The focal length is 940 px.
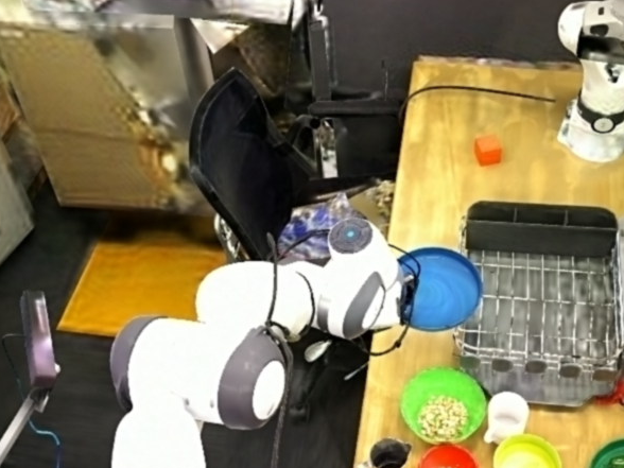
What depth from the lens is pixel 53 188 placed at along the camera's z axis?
10.787ft

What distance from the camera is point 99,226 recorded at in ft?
10.749

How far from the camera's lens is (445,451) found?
1727 mm

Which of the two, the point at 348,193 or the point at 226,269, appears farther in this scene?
the point at 348,193

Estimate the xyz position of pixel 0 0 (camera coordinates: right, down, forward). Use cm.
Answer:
(-93.8, -70.3, 282.2)

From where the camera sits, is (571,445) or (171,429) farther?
(571,445)

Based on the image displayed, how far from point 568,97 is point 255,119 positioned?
0.804m

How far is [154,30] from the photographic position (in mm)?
2676

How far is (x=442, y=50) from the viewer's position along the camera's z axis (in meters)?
2.530

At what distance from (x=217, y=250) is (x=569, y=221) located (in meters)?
1.470

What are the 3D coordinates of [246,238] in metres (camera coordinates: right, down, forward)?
(-0.153, 0.010, 2.198)

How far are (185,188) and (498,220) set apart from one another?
1440mm

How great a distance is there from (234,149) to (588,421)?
103.6cm

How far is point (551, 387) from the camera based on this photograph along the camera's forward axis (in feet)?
5.940

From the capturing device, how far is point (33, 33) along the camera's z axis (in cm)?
276.3

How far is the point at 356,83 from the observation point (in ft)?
8.765

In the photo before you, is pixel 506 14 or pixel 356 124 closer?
pixel 506 14
